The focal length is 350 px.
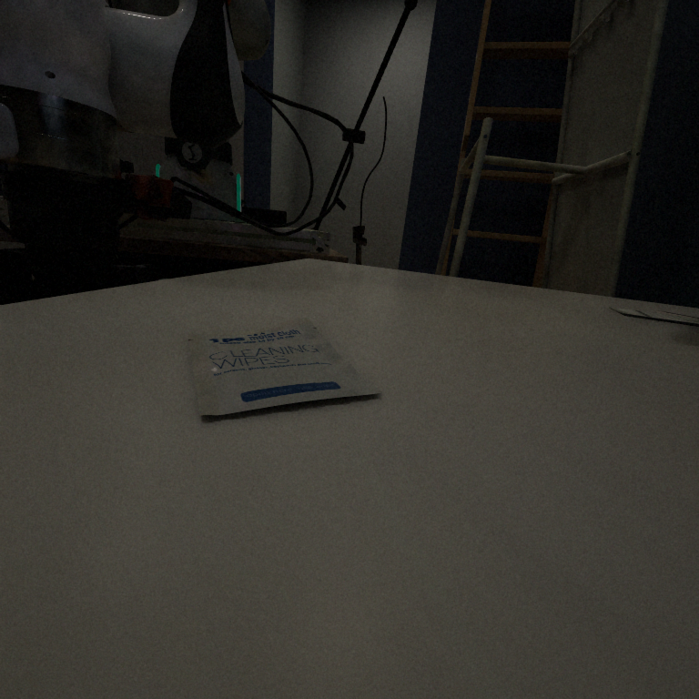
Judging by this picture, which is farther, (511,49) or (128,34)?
(511,49)

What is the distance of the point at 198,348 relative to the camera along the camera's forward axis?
0.141m

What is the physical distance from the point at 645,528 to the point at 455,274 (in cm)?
77.1

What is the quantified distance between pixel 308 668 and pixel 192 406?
0.075 metres

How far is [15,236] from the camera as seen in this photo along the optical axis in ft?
0.900

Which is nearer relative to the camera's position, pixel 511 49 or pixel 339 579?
pixel 339 579

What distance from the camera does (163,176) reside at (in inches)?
25.85

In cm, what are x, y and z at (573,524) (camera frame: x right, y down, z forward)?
(4.7, 3.7, 7.3)

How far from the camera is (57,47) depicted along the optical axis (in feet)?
0.781

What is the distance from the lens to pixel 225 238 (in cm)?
66.4

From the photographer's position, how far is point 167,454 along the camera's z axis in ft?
0.267

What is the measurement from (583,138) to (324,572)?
3.952 ft

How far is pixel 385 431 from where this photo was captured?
0.329 feet

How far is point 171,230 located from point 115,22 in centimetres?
37.7

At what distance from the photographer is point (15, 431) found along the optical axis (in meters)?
0.084

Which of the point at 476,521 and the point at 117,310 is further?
the point at 117,310

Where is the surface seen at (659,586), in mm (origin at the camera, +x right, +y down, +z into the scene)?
(55, 42, 62)
